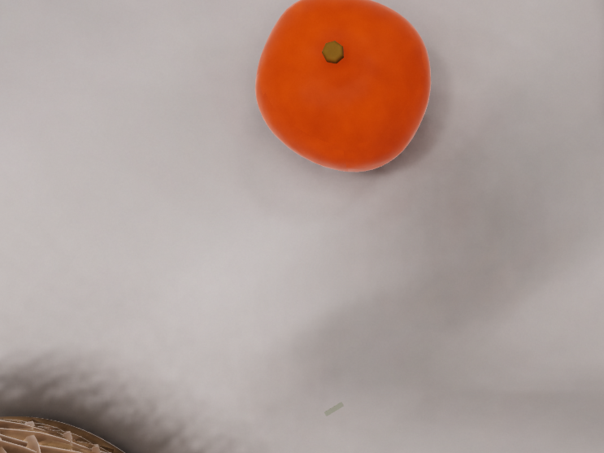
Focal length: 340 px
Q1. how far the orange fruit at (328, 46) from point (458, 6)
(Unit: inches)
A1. 3.8 inches

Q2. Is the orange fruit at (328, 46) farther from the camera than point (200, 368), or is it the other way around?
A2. point (200, 368)

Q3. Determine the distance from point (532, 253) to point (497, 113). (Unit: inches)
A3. 3.0 inches

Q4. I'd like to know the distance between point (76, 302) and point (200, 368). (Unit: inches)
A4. 2.9 inches

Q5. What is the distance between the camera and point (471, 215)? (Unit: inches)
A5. 6.3 inches

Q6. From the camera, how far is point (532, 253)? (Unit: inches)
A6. 6.0 inches

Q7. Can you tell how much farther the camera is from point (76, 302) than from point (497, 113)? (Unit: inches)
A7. 2.2 inches

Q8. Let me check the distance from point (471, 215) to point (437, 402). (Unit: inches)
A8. 3.8 inches

